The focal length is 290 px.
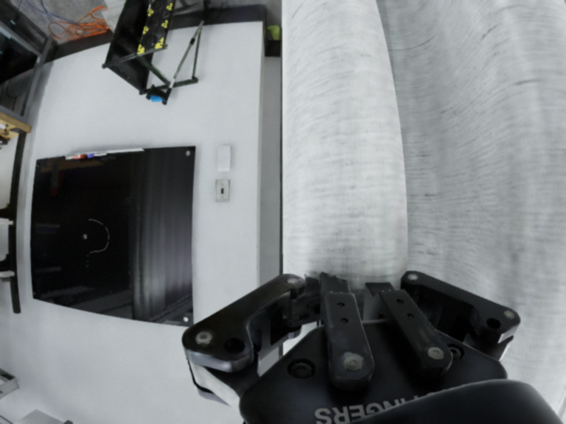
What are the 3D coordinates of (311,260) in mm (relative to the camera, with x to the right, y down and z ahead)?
(13, 23, 131)

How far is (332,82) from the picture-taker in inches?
4.97

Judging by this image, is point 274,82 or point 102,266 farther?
point 274,82

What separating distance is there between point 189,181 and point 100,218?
562mm

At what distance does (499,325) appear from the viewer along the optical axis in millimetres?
79

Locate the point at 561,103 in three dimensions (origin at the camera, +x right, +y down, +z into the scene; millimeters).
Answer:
(132, -52, 82)

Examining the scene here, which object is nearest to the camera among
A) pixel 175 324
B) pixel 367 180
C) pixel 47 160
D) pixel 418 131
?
pixel 367 180

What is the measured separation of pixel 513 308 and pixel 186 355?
0.481ft

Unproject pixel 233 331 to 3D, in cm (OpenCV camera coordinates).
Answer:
(-1.6, 3.8, 8.5)

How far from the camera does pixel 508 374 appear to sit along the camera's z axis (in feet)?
0.317

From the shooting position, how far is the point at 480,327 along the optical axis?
8.0 cm

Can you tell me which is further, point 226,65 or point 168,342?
point 226,65

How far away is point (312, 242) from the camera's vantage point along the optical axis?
0.431ft

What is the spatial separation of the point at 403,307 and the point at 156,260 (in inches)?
54.83

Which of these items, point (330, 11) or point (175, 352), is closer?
point (330, 11)

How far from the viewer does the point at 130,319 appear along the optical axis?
1.302 metres

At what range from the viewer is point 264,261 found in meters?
1.706

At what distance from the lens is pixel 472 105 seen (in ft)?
0.488

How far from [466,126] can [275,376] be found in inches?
7.50

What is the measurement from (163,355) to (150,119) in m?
1.272

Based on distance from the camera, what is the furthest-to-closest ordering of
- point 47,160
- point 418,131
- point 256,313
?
1. point 47,160
2. point 418,131
3. point 256,313

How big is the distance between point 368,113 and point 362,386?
0.107 metres

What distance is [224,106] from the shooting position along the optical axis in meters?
1.398
